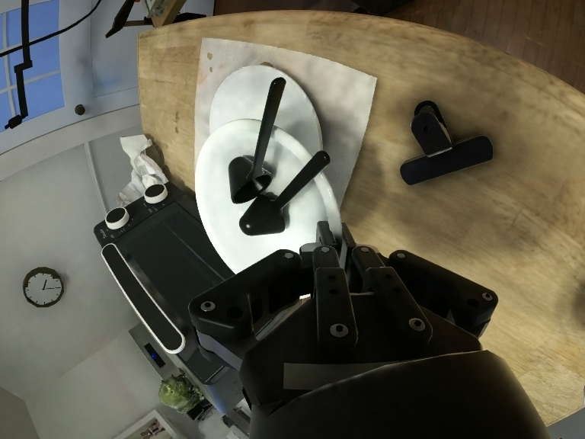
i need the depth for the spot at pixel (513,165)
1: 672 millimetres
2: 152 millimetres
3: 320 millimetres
2
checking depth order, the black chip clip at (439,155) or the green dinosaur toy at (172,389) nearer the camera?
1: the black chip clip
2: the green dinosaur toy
1
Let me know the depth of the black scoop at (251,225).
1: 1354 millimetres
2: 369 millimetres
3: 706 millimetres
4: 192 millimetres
4
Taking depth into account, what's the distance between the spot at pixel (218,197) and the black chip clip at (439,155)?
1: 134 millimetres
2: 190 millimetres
2
